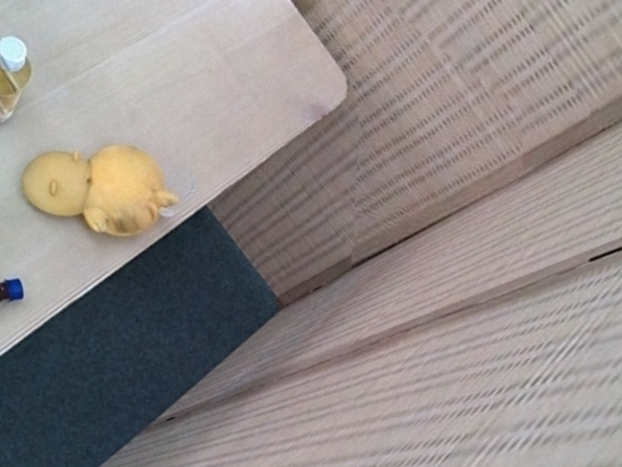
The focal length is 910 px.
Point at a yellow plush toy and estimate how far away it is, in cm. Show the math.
Position in the image: (128, 202)
Opposite edges: (28, 199), (163, 186)
Span in pixels = √((163 - 28)² + (199 - 186)²) = 136 px
Actual span ≈ 19.3 cm
Distance = focal length × actual span / span in pixels = 910 × 19.3 / 136 = 129.1 cm
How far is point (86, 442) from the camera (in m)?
2.04
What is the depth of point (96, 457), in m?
2.04
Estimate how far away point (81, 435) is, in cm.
203.9
